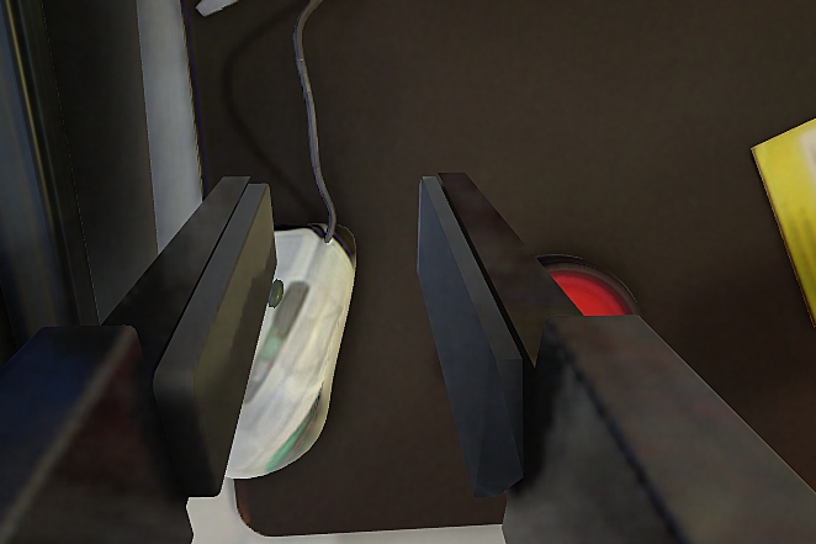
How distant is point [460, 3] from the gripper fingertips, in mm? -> ~172 mm
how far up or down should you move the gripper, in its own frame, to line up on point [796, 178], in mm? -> down: 42 mm
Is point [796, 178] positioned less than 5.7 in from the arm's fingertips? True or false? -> false
